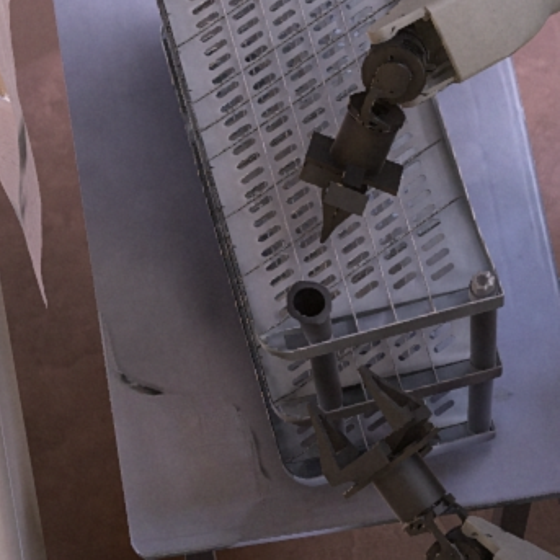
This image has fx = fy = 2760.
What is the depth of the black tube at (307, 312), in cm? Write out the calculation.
True size ~ 4.3 cm
Edge pixels: (289, 313), (331, 311)
Size in pixels = sqrt((331 - 289)**2 + (313 - 311)**2) = 42 px
Depth = focal length * true size / size in pixels = 2760 * 4.3 / 42 = 282.6 cm
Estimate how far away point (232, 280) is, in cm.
347.0
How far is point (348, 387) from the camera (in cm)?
315.2
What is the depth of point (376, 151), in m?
2.847
